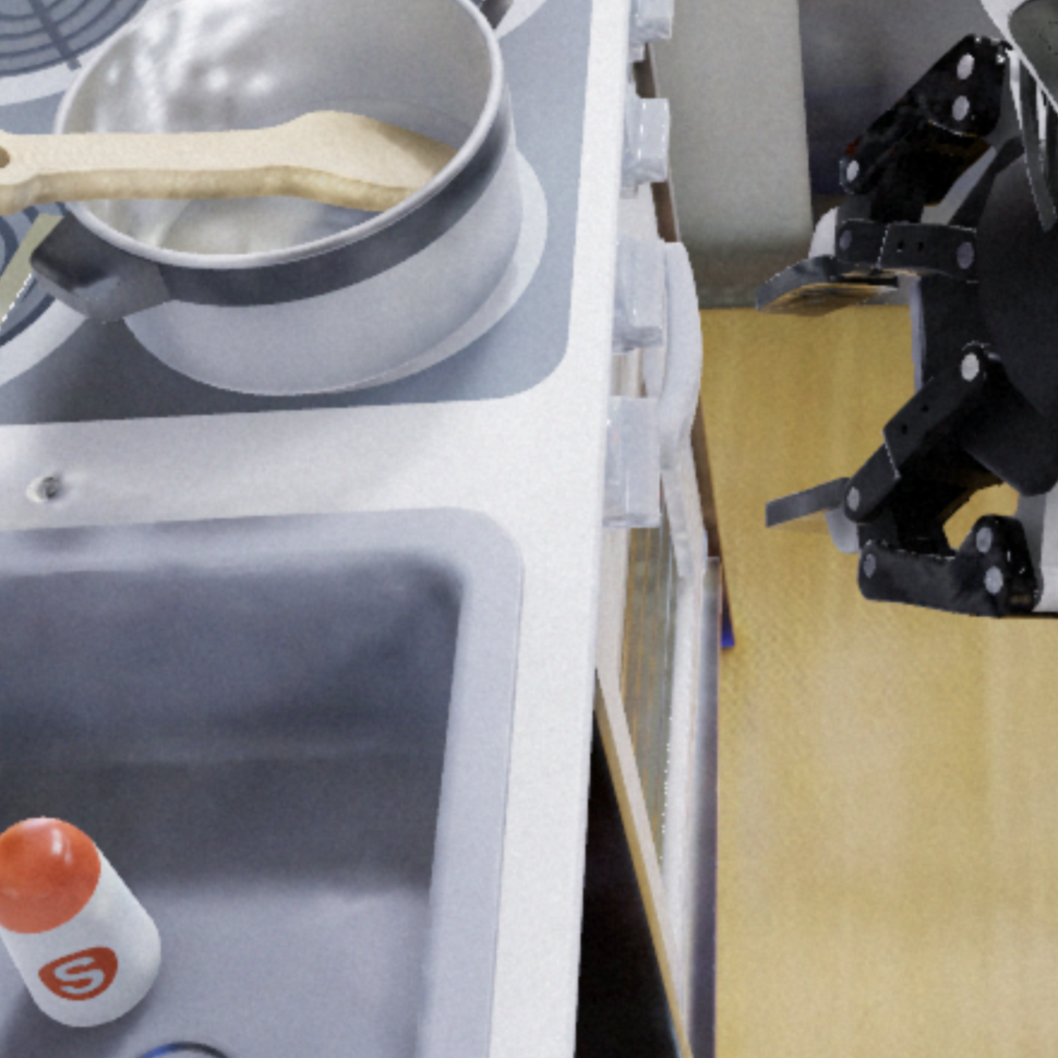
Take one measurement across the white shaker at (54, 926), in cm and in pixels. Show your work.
True span ≈ 3.2 cm
Edge pixels: (9, 950), (127, 888)
Apparent span = √((127 − 9)² + (950 − 888)²) = 133 px
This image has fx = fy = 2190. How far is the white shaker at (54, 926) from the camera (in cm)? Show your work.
Distance = focal length × true span ÷ apparent span = 2190 × 3.2 ÷ 133 = 52.7 cm
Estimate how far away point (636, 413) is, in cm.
64.4
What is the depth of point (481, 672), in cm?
52.5
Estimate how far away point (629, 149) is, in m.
0.719
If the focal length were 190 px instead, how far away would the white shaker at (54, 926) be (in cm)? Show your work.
Distance = focal length × true span ÷ apparent span = 190 × 3.2 ÷ 133 = 4.6 cm
